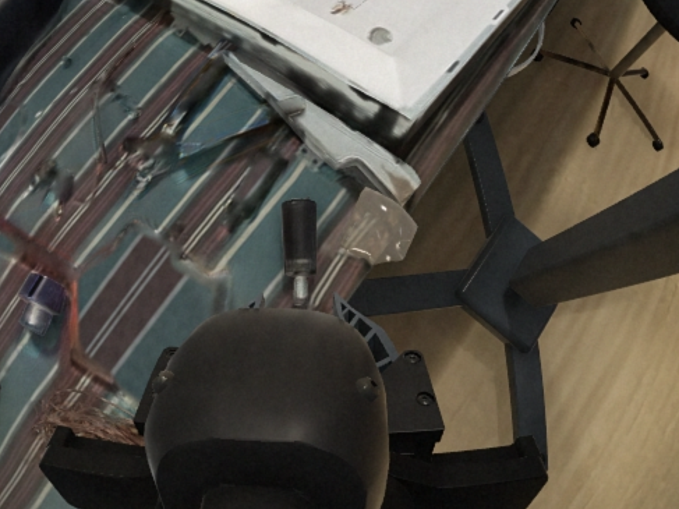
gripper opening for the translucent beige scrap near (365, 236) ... 0.04 m
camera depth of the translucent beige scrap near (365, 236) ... 0.23 m
